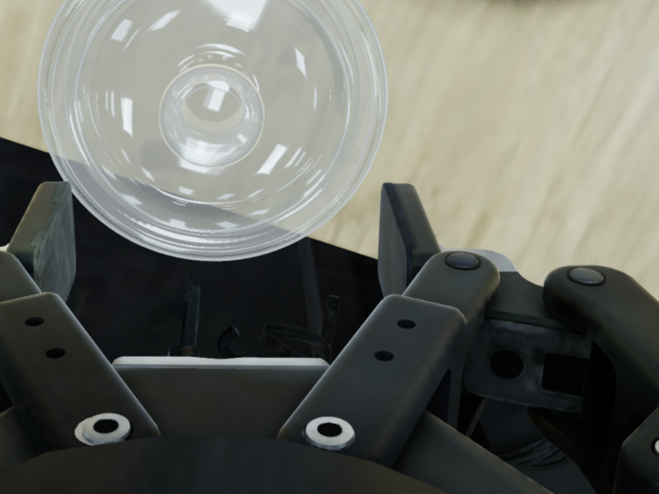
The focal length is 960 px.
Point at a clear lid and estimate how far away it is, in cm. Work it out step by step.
Position in the image: (205, 143)
Endpoints: (37, 92), (388, 92)
Apparent size = 388 - 37 = 351 px
Real size ≈ 8.8 cm
Depth = focal length · real size / apparent size = 960 · 8.8 / 351 = 24.1 cm
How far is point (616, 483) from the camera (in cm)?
11.1
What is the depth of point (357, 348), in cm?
12.3
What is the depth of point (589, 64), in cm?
25.7
